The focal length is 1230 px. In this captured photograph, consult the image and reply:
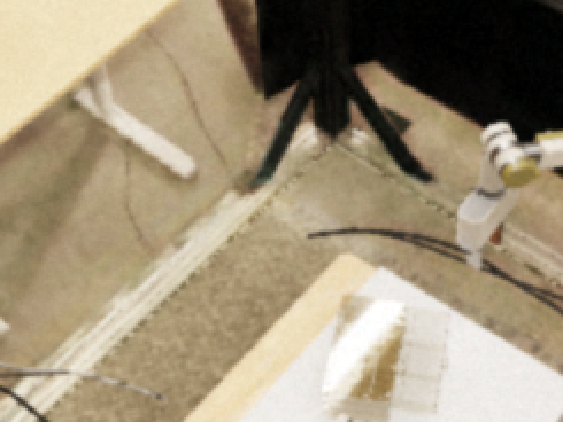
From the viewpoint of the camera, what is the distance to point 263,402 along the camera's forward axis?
244.7cm

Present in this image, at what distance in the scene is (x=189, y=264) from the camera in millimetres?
3345

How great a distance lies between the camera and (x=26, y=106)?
9.121 feet

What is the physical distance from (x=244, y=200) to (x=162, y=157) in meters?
0.297

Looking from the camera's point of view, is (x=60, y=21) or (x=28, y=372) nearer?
(x=60, y=21)

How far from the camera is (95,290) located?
3.355 m

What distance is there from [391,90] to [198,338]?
1036mm

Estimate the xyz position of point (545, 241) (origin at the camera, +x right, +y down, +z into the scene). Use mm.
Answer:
(731, 86, 3368)

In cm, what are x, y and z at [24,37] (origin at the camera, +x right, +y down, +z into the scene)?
(-60.7, -41.0, 292.1)

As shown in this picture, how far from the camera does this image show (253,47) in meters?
3.910

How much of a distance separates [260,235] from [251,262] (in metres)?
0.097

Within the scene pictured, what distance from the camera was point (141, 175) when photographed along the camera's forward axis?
360.0 cm

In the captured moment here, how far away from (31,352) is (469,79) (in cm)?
144.9

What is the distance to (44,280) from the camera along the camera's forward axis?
338.4 cm

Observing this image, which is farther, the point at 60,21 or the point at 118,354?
the point at 118,354

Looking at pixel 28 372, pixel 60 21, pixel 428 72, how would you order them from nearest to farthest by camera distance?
pixel 60 21 → pixel 28 372 → pixel 428 72

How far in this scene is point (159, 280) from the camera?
331.2cm
